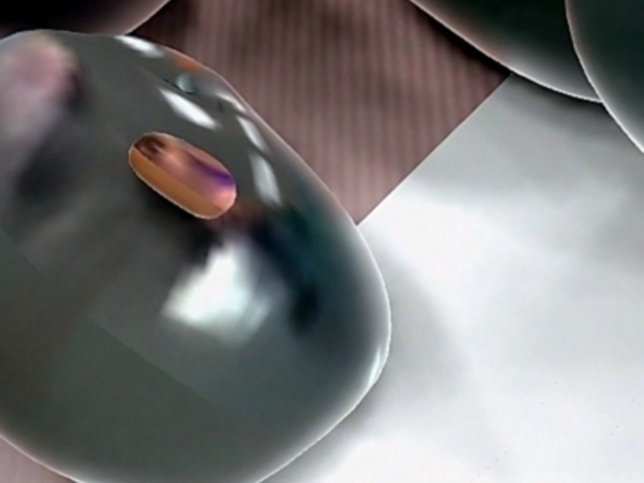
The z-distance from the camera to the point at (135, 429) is 37.6 centimeters.
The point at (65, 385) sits 37.2 centimeters from the camera.
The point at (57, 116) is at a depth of 39.6 centimeters.
